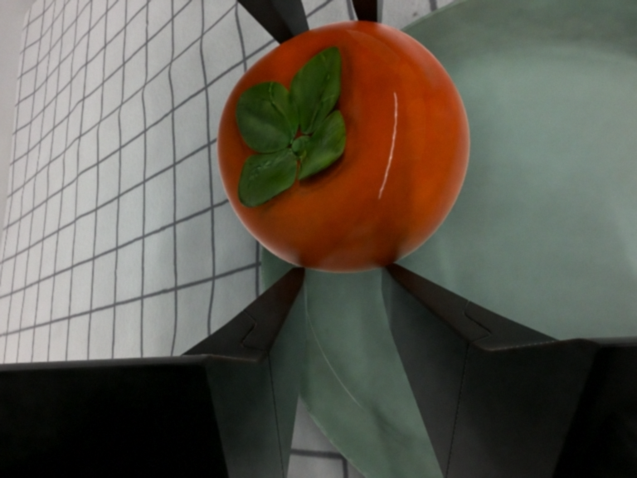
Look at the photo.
**the camera and the spot at [249, 80] less than 23 centimetres apart?**
yes

**If I'm looking through this camera, how far away is the orange persimmon seen at [333, 139]? No need to be exact. Say it as you would aloud.**
nine centimetres

**I'd like the distance from the camera to the spot at [97, 178]. No need to be exact. Say it as you would aloud.**
thirty-two centimetres

**I'm trying to tell which is farther from the camera, the spot at [441, 91] or the spot at [344, 279].**
the spot at [344, 279]

**Tell me which of the spot at [444, 276] and the spot at [520, 451] sits nearer to the lens.**
the spot at [520, 451]

